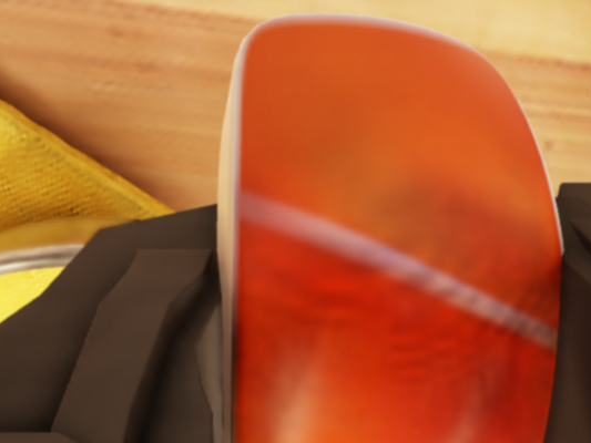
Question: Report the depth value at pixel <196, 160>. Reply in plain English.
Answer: The range from the camera to pixel <196, 160> is 169 millimetres.

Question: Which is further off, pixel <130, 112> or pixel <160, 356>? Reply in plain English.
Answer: Between pixel <130, 112> and pixel <160, 356>, the one lying at greater depth is pixel <130, 112>.

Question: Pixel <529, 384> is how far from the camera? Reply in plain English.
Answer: Seen from the camera, pixel <529, 384> lies at a depth of 64 millimetres.

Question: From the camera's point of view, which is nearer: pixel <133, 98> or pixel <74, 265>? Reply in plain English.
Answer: For pixel <133, 98> versus pixel <74, 265>, closer to the camera is pixel <74, 265>.

